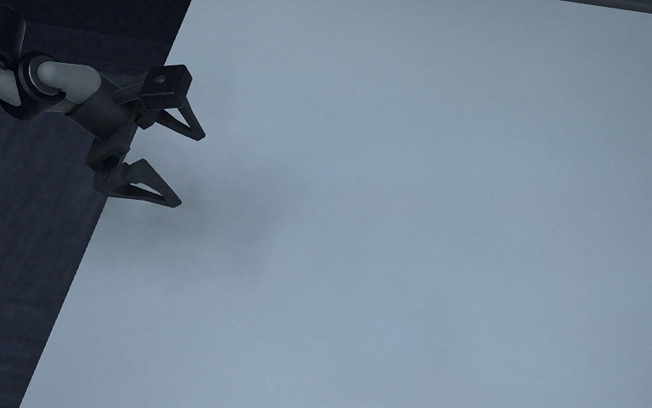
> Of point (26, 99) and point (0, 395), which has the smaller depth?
point (26, 99)
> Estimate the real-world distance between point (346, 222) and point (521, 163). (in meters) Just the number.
0.24
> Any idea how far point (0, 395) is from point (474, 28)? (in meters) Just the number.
1.00
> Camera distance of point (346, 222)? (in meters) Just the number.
1.87
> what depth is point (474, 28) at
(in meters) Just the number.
2.16
